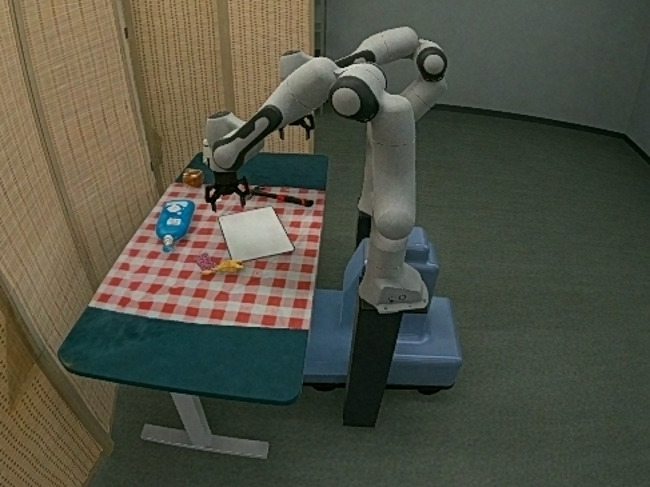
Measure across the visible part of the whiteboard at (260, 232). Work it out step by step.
Real size ≈ 22.9 cm
Edges: (224, 240), (284, 228)
Size in pixels = √((284 - 224)² + (240 - 228)²) = 61 px
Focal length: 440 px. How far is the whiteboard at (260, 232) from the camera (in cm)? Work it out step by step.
Distance from the camera = focal length × real size / size in pixels = 440 × 22.9 / 61 = 165.2 cm
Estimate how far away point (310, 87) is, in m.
1.00
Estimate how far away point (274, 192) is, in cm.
185.7
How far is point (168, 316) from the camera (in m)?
1.31
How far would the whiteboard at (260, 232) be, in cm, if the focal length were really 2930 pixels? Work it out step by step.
Distance from the camera = focal length × real size / size in pixels = 2930 × 22.9 / 61 = 1100.0 cm
